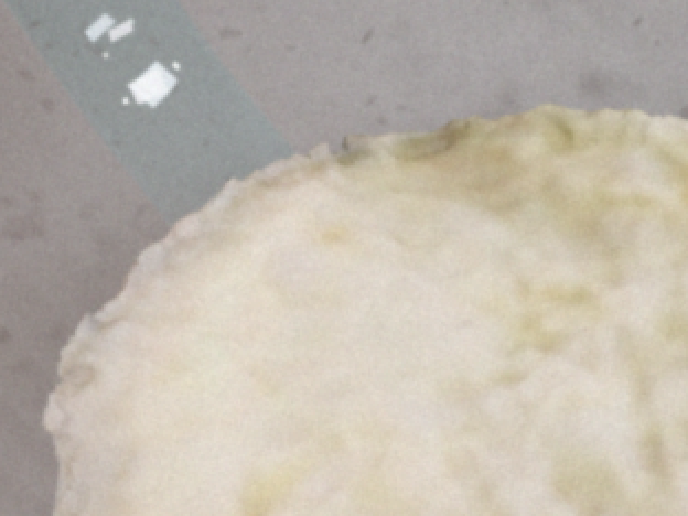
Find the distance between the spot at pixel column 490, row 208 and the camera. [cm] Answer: 14 centimetres.
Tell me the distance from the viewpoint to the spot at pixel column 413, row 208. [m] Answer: 0.14 metres.
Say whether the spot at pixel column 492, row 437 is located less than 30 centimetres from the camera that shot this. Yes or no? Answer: Yes.
